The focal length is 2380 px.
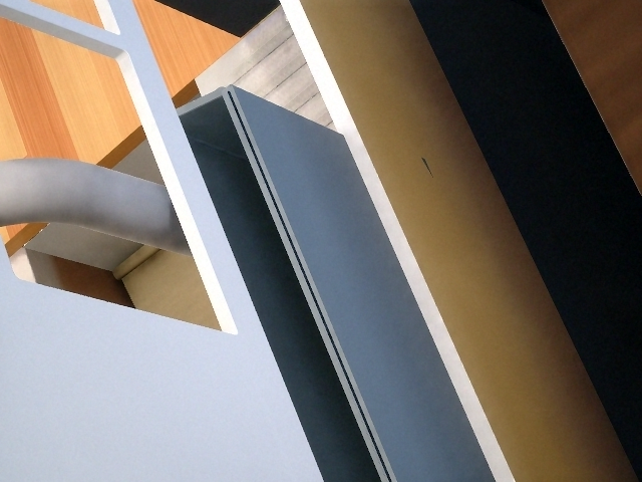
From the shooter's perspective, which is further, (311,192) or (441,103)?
(441,103)

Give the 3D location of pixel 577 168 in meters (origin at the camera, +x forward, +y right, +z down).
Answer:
(1.176, 0.127, -0.036)

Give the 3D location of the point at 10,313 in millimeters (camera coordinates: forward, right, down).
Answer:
(738, -96, 23)

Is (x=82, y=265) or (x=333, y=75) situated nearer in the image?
(x=333, y=75)

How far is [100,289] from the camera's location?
130.7 centimetres

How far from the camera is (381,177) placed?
99.1 cm

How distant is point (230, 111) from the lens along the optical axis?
95.1 centimetres

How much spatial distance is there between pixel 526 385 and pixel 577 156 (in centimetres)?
23.6

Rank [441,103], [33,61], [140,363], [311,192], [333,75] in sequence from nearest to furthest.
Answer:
[140,363] → [311,192] → [333,75] → [441,103] → [33,61]

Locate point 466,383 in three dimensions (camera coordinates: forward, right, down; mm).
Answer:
(939, 58, 56)

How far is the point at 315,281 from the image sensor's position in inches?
35.72

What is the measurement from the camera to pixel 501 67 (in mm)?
1180

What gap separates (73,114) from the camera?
1253 mm

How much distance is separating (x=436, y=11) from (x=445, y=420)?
30.1cm

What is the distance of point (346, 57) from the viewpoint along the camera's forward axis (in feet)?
3.407

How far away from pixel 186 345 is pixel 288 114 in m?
0.196

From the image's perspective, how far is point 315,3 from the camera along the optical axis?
3.439 ft

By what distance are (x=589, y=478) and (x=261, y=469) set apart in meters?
0.220

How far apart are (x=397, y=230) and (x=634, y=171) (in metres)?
0.153

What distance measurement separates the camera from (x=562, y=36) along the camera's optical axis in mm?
881

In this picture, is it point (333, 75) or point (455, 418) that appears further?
point (333, 75)

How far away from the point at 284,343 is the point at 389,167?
0.336 ft

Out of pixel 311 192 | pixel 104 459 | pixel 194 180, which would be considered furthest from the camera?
pixel 311 192
